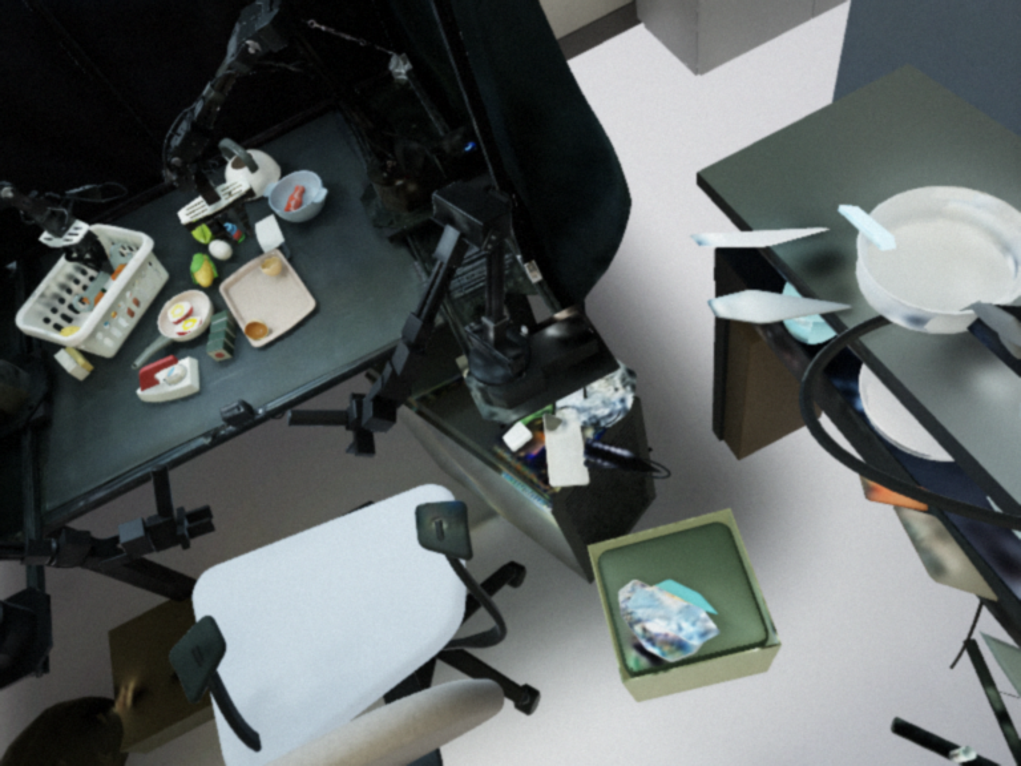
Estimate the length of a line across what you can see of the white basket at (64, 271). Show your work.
Real size ≈ 20.4 cm
Opposite edges: (56, 263), (138, 321)
Size in pixels = √((138 − 56)² + (321 − 263)²) = 100 px
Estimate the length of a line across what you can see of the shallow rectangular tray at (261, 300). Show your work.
Real size ≈ 14.8 cm
Opposite edges: (235, 318), (297, 276)
Size in pixels = √((297 − 235)² + (318 − 276)²) = 75 px
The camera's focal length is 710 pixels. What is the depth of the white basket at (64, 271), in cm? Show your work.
Distance = focal length × real size ÷ size in pixels = 710 × 20.4 ÷ 100 = 144.8 cm
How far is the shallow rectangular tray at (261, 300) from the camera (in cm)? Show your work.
Distance = focal length × real size ÷ size in pixels = 710 × 14.8 ÷ 75 = 140.1 cm
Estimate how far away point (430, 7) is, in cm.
131.7
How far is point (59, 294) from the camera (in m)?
1.487
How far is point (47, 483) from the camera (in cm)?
134.7
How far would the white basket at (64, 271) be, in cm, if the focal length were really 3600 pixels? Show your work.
Distance = focal length × real size ÷ size in pixels = 3600 × 20.4 ÷ 100 = 734.4 cm
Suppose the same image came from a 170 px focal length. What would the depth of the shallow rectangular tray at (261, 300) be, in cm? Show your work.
Distance = focal length × real size ÷ size in pixels = 170 × 14.8 ÷ 75 = 33.5 cm
